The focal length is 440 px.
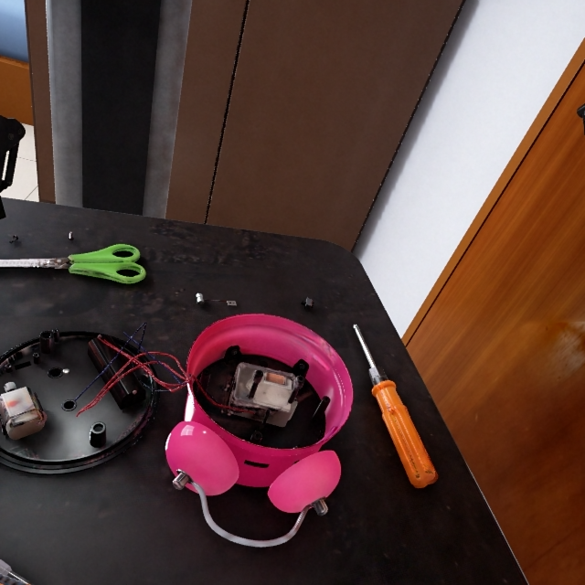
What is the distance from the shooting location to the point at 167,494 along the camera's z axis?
11.00 inches

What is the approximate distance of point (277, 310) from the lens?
1.461 feet

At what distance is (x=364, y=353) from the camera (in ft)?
1.421

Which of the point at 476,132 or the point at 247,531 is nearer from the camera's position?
the point at 247,531

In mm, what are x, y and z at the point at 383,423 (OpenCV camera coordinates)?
(77, 111, 373)

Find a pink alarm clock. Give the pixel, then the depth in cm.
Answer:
[259, 349], 36.1 cm

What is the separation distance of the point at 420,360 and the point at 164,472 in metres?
0.871

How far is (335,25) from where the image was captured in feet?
4.054

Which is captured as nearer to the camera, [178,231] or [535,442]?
[178,231]

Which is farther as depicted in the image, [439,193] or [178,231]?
[439,193]

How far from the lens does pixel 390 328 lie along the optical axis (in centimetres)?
47.5

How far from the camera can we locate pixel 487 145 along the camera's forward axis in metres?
0.997

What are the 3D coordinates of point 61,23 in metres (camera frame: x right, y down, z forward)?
(-0.282, -0.329, 0.540)

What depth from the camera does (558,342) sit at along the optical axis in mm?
657

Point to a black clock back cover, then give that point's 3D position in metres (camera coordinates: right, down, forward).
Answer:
[39, 418], at (-0.155, 0.077, 0.272)

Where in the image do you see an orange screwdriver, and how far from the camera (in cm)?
(419, 462), 33.0 cm

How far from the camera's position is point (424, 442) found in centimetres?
36.9

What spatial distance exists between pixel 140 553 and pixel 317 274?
0.334m

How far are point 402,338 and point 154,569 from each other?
101.6cm

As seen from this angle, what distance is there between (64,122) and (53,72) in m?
0.063

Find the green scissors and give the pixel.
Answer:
[95, 265]
